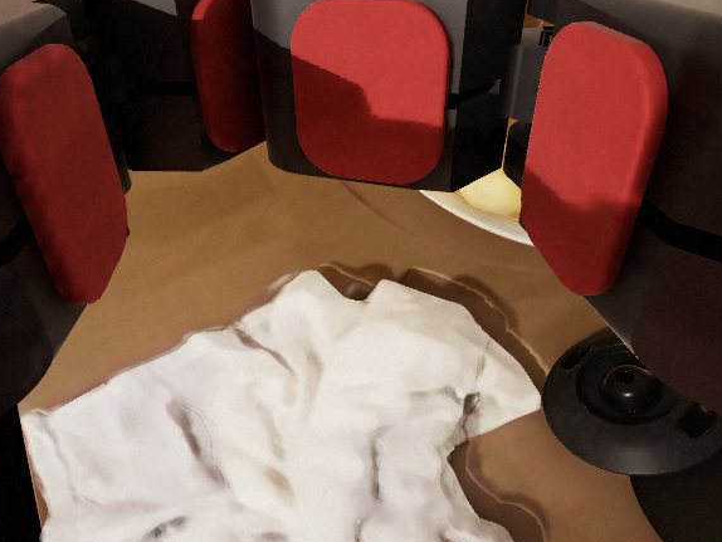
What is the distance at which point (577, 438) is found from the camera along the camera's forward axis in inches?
10.90

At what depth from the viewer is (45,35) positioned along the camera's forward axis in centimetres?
7.1

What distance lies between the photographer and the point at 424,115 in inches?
3.91

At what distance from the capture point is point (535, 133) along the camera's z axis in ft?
0.28

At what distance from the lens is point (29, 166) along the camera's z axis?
0.06 meters

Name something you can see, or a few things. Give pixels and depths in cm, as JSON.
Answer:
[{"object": "white crumpled cloth", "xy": [209, 487], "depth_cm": 27.1}]

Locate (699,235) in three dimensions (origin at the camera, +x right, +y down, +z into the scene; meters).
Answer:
(0.038, -0.004, 0.064)

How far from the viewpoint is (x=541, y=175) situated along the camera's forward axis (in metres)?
0.09

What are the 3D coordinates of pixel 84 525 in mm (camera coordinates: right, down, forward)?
(-134, 122, 255)

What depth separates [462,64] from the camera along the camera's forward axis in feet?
0.31

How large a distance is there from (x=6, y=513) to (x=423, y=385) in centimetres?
47.4

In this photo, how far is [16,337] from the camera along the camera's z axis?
6.5 cm

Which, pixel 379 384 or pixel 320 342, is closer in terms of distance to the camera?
pixel 379 384

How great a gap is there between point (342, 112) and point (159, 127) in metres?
0.04

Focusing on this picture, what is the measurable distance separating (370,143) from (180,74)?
0.136 ft

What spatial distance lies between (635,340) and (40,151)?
0.255ft

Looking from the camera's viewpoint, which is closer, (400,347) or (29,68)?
(29,68)

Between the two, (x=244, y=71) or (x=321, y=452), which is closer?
(x=244, y=71)
